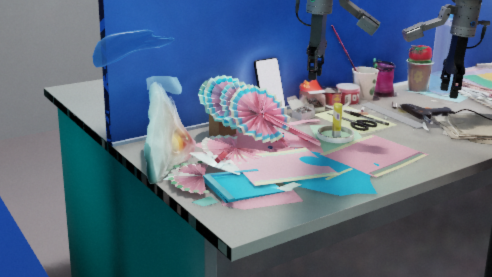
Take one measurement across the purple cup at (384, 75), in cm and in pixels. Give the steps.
True size ≈ 10.8 cm
Edges: (384, 61), (384, 97)
Size in pixels = 97 − 61 = 36 px
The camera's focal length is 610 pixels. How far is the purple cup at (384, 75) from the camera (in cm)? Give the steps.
Depth = focal length × true size / size in pixels = 610 × 10.8 / 36 = 183.0 cm
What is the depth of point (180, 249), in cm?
115.8
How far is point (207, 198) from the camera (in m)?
1.13
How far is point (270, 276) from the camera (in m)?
2.14
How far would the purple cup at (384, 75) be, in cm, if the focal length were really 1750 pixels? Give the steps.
Depth = focal length × true size / size in pixels = 1750 × 10.8 / 36 = 525.0 cm
